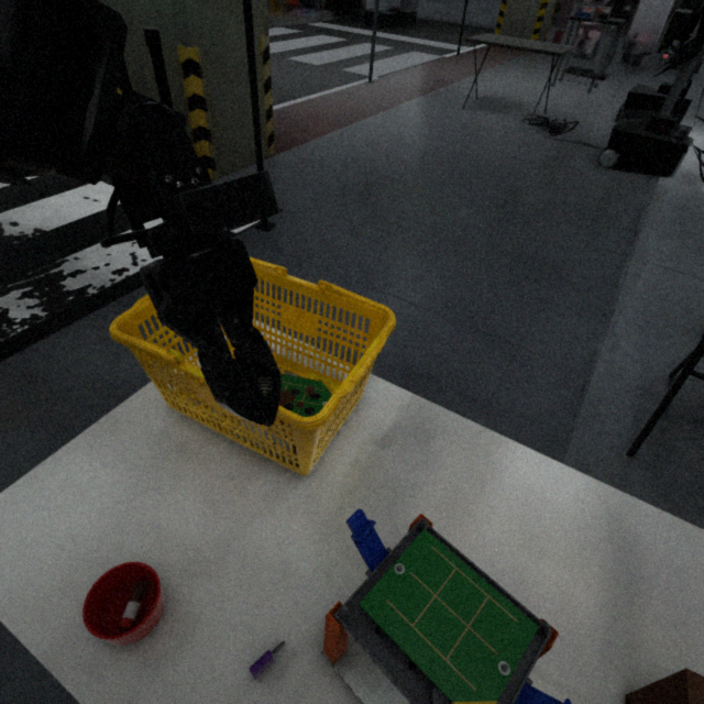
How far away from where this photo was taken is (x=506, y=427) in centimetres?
163.0

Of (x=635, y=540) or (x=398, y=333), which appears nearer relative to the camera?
(x=635, y=540)

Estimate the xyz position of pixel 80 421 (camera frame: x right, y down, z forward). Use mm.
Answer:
(-937, 241, 1531)

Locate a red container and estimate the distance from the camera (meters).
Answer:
[110,596], 0.531 meters

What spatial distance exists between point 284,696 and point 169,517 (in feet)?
0.874

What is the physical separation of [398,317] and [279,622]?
164.8 centimetres

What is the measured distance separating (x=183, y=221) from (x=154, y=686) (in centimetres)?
48.8

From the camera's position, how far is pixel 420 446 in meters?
0.728

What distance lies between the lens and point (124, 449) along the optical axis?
27.11 inches

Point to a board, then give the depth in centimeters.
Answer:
[428,607], 40.4 centimeters

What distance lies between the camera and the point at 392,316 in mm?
670

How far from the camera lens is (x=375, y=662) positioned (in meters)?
0.391

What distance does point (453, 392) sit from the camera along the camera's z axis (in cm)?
174.4

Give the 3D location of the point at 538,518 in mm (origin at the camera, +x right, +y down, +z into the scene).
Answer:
(272, 243, 646)

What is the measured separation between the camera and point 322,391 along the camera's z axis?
78.6cm

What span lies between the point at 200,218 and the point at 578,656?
621 mm

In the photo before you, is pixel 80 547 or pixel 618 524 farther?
pixel 618 524

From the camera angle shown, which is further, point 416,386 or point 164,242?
point 416,386

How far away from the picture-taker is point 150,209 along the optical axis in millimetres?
404

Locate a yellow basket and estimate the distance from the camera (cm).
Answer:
(334,419), 66.1 cm
